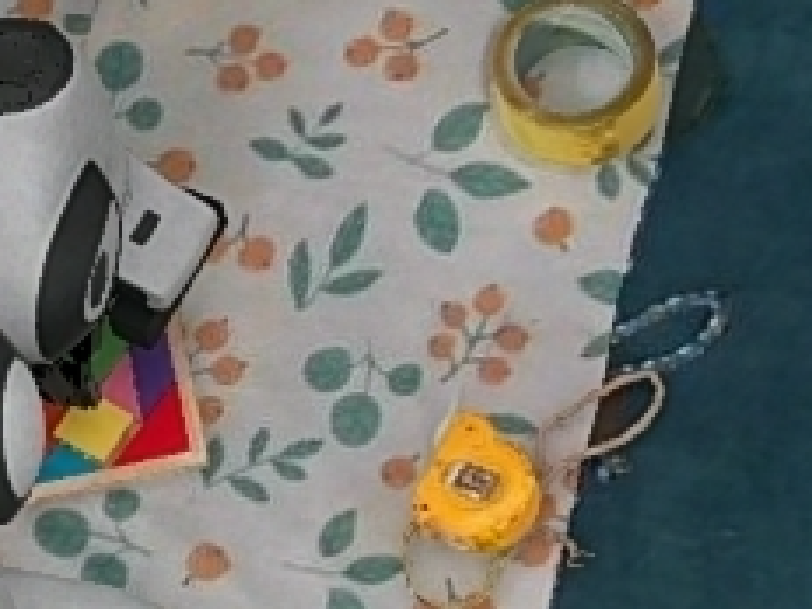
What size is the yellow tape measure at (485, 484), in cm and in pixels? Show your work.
True span ≈ 7.0 cm
Endpoints: (453, 545), (509, 441)
Span in pixels = √((509 − 453)² + (545 − 441)²) = 118 px
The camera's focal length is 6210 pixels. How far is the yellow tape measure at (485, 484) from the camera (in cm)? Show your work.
Depth = focal length × true span / span in pixels = 6210 × 7.0 / 118 = 368.4 cm
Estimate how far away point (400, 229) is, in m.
3.791
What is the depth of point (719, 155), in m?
3.812
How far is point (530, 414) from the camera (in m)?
3.727
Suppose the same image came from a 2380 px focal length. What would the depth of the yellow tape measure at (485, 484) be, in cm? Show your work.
Depth = focal length × true span / span in pixels = 2380 × 7.0 / 118 = 141.2 cm
